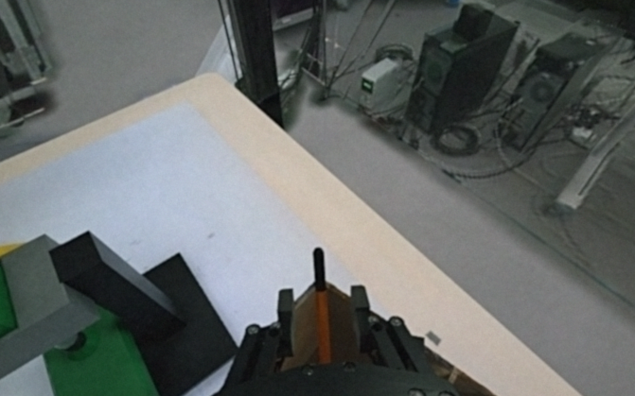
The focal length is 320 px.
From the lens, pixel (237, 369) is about 11.8 centimeters away.
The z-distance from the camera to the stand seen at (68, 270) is 20.3 centimeters.
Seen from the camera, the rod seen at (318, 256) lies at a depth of 18.1 centimeters.
